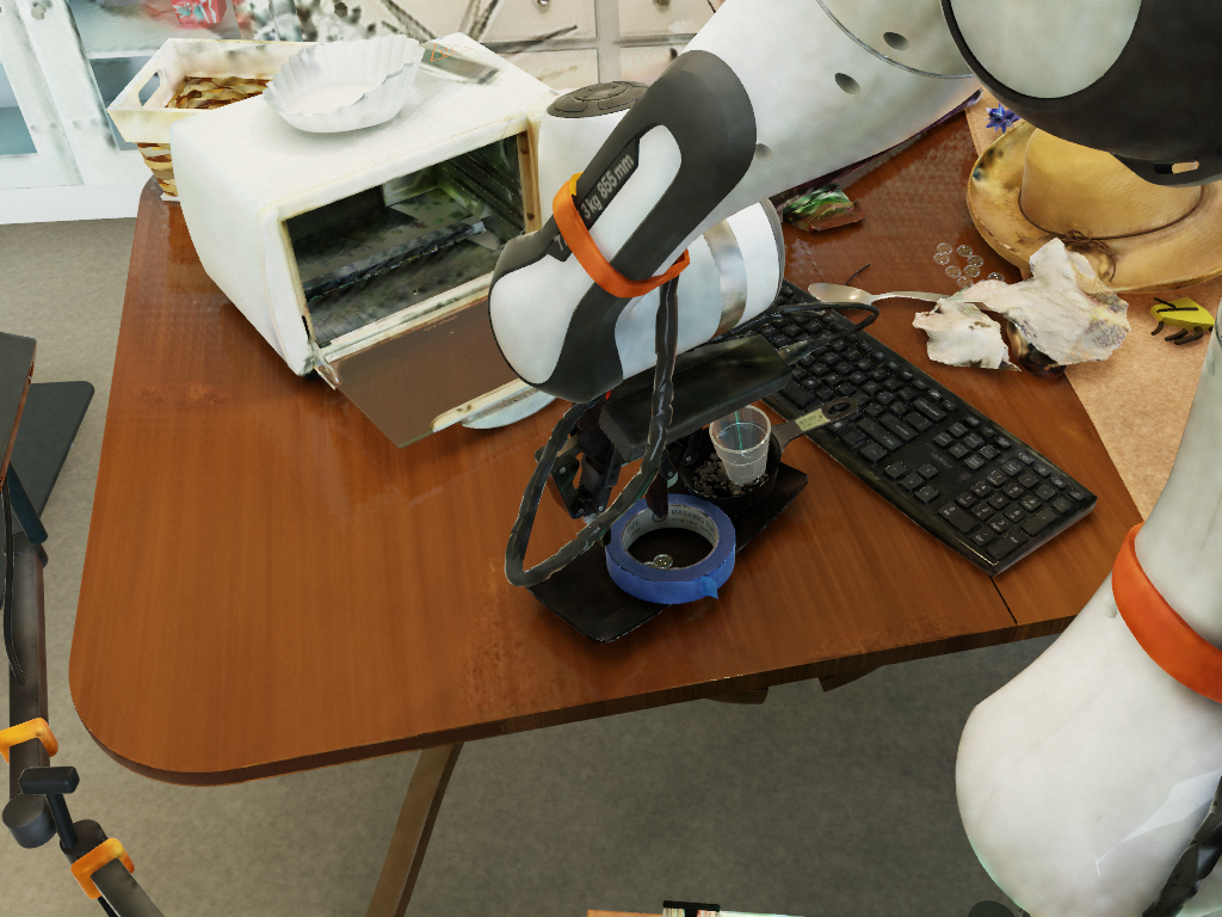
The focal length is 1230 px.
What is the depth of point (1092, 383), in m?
1.200
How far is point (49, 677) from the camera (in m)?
1.952
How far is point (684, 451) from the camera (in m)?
0.944
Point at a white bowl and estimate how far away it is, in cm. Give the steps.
Pixel: (326, 98)
Edge pixels: (264, 95), (416, 76)
Size in the image = √((416 − 264)² + (95 − 76)²) = 153 px
True size ≈ 15.3 cm
Depth = focal length × true size ÷ size in the image = 1230 × 15.3 ÷ 153 = 123.0 cm
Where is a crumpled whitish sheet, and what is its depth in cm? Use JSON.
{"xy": [1077, 324], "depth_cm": 121.0}
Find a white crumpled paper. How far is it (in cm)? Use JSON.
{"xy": [957, 346], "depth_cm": 122.7}
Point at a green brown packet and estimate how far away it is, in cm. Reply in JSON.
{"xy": [806, 215], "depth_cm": 141.7}
